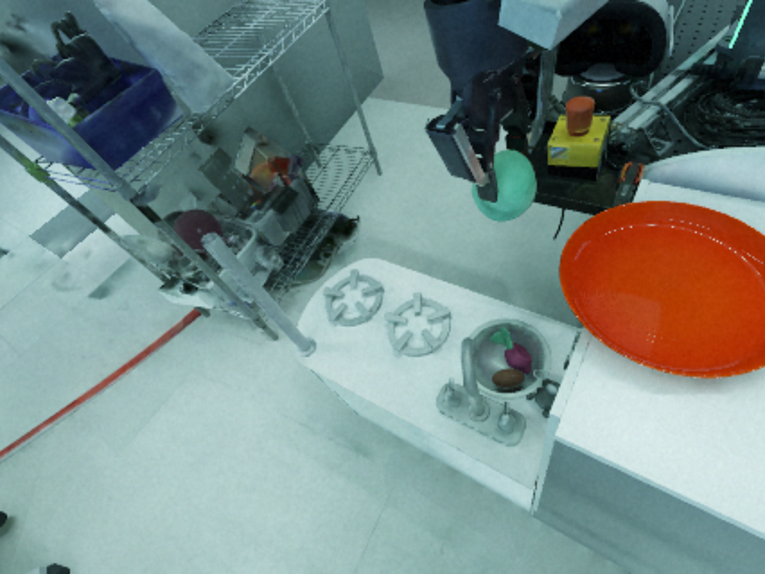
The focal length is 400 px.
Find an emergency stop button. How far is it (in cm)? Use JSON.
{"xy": [571, 156], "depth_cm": 58.2}
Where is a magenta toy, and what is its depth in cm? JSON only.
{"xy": [523, 357], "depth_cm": 74.6}
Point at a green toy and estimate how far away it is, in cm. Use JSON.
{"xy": [518, 176], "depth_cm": 37.6}
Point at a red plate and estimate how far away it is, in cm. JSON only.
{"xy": [719, 298], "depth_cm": 33.9}
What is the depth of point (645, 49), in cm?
64.4
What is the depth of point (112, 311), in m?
1.689
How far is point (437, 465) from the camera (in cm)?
108.4
